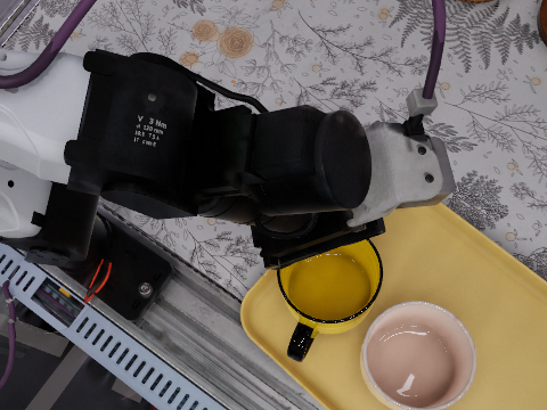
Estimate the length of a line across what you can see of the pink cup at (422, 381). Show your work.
True span ≈ 8.6 cm
Edge pixels: (393, 409), (471, 336)
Apparent span = √((471 - 393)² + (409 - 336)²) = 107 px
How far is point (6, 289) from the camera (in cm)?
70.2
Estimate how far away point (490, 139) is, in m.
0.68
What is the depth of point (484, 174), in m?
0.67
